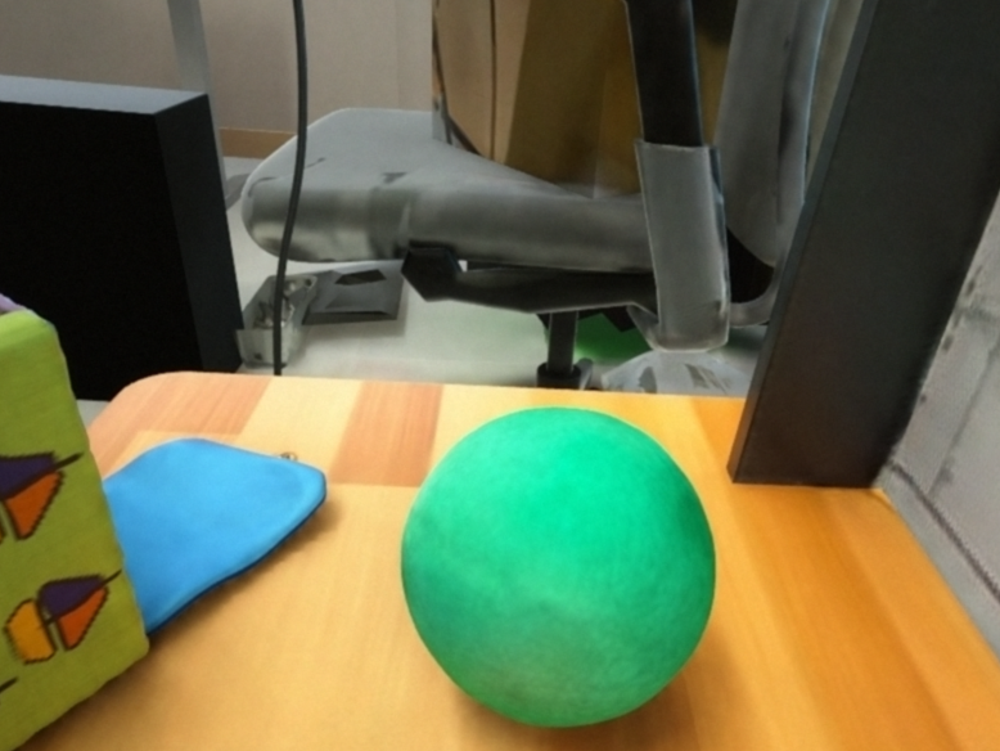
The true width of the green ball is 6 centimeters.
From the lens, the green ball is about 12 centimeters away.
